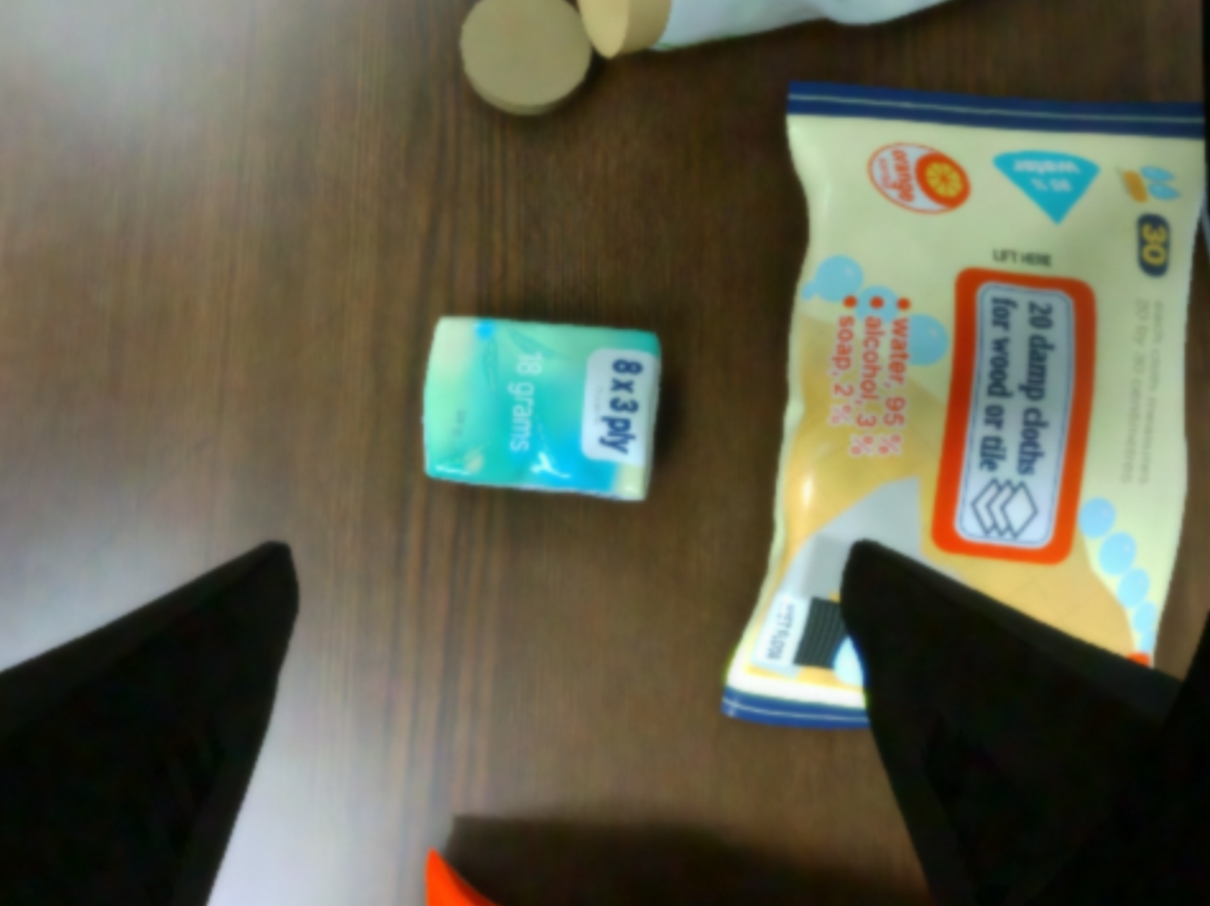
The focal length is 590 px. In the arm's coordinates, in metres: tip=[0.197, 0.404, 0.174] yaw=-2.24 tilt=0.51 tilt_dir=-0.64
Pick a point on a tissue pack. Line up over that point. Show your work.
Tissue pack: at (539, 399)
Where the gripper would land: (564, 499)
Gap right in the image ≈ -0.008 m
Gap up in the image ≈ 0.034 m
Image right, in the arm's axes = (cos(yaw), sin(yaw)) = (cos(-2.24), sin(-2.24)) = (-0.620, -0.784)
Image up, in the arm's axes = (-sin(yaw), cos(yaw)) = (0.784, -0.620)
Move = gap right * image right + gap up * image up = -0.008 * (-0.620, -0.784) + 0.034 * (0.784, -0.620) = (0.032, -0.015) m
New position = tip + move = (0.197, 0.404) + (0.032, -0.015) = (0.229, 0.389) m
Distance to move = sqrt(0.032^2 + (-0.015)^2) = 0.035 m
Lined up already (within 0.02 m)? 0.035 >= 0.02, so no
